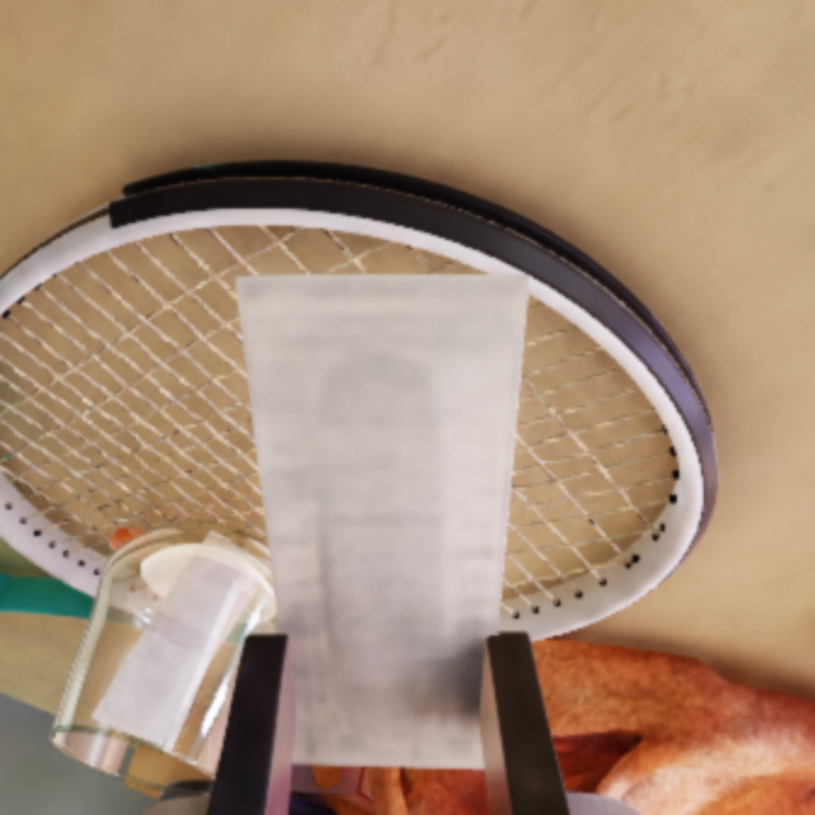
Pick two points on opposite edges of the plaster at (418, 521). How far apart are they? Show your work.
Real size ≈ 3.6 cm
Opposite edges: (264, 521), (506, 521)
Size in pixels = 506 - 264 = 242 px
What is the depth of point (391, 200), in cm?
19.1
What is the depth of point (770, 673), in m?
0.37
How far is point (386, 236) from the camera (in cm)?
19.3
